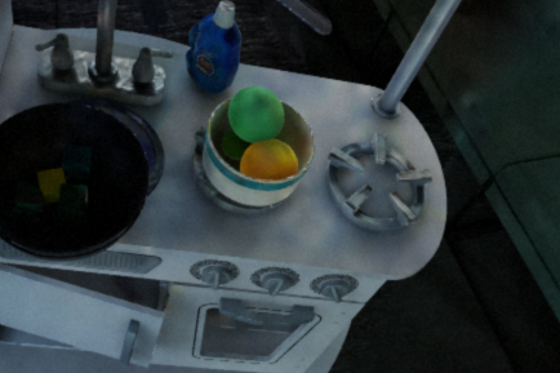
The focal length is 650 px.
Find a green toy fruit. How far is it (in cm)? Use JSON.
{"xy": [266, 118], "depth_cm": 70.3}
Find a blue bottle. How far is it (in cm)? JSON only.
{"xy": [201, 62], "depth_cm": 82.4}
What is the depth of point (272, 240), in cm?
76.2
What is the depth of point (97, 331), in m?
0.858
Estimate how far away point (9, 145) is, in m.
0.686
